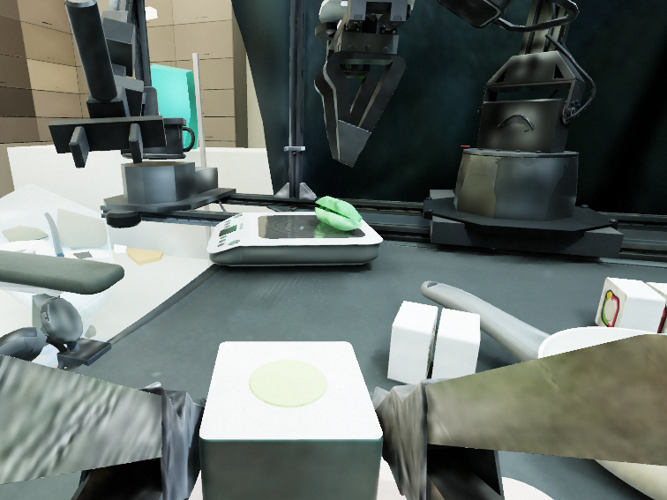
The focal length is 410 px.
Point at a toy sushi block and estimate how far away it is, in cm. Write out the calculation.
Pixel: (298, 449)
Endpoints: (199, 431), (381, 431)
Apparent size = 381 - 199 = 182 px
Real size ~ 3.6 cm
Depth = focal length * real size / apparent size = 410 * 3.6 / 182 = 8.1 cm
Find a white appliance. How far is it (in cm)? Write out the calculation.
Pixel: (241, 235)
Endpoints: (209, 240), (381, 237)
Apparent size = sqrt((381 - 209)**2 + (240 - 237)**2) = 172 px
Real size ~ 18.6 cm
Depth = focal length * real size / apparent size = 410 * 18.6 / 172 = 44.3 cm
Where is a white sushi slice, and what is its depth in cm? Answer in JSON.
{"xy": [447, 364], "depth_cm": 22.2}
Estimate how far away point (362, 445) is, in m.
0.08
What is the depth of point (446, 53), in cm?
65.4
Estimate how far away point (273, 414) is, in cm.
8.6
